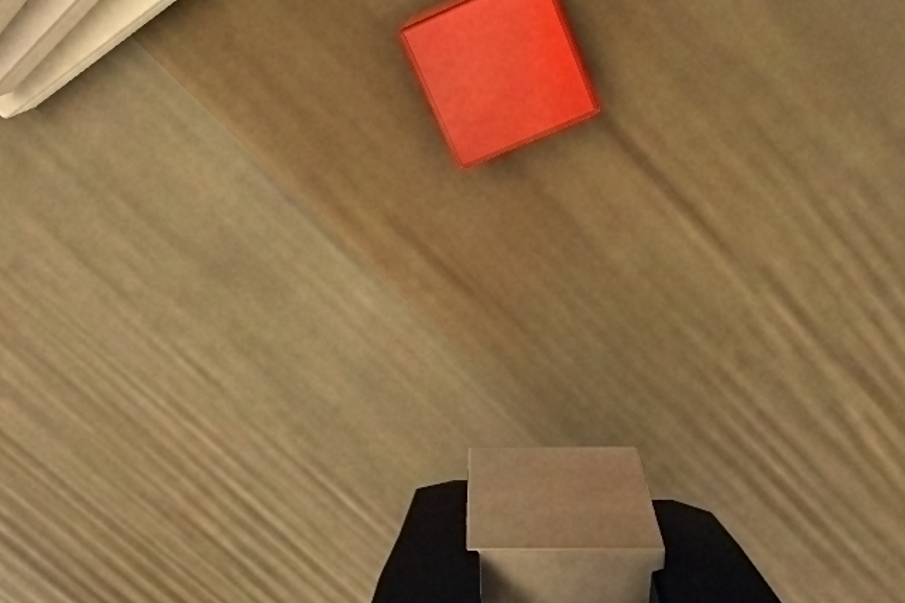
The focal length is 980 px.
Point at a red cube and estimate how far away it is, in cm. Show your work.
Position in the image: (490, 36)
Opposite edges: (426, 97), (571, 34)
Apparent size = √((571 - 426)² + (97 - 34)²) = 158 px
Actual size ≈ 2.9 cm
Depth = focal length · actual size / apparent size = 980 · 2.9 / 158 = 18.0 cm
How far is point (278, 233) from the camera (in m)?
0.221
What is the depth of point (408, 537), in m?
0.143
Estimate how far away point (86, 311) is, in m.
0.227
